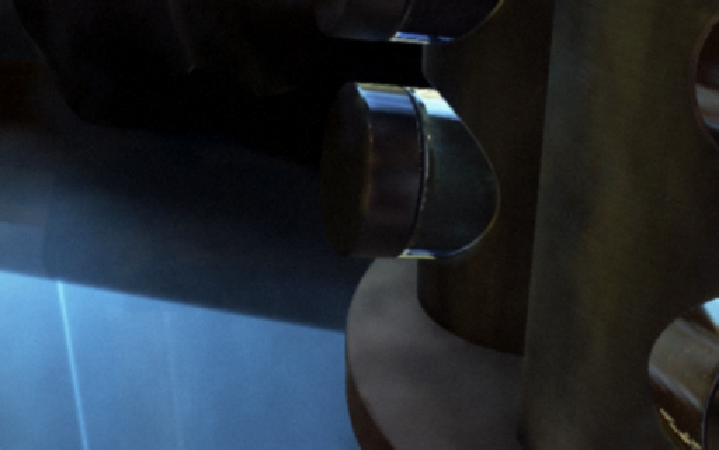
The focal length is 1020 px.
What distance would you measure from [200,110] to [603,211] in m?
0.308

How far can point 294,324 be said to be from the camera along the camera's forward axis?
320 millimetres

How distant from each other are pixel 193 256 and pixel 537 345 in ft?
0.569

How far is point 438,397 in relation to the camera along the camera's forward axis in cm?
24.6

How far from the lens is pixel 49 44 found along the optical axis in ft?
1.483

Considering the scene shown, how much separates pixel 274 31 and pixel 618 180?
8.10 inches

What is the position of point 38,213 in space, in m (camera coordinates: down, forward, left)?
(-0.005, 0.388, 0.121)

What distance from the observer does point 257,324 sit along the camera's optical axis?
320 mm

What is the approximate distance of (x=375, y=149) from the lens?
0.235 metres

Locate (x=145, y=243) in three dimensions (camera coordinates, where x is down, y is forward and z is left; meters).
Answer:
(0.007, 0.366, 0.077)

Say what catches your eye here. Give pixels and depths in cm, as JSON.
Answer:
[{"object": "rack jar", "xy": [400, 170], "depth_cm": 23.7}]

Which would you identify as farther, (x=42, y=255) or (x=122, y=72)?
(x=122, y=72)

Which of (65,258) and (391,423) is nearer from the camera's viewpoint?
(391,423)

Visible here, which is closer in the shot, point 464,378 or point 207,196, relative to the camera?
point 464,378

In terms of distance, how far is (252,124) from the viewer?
45.9cm

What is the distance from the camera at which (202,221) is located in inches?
15.03

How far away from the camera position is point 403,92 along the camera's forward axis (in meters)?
0.249

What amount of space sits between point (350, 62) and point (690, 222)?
0.661ft
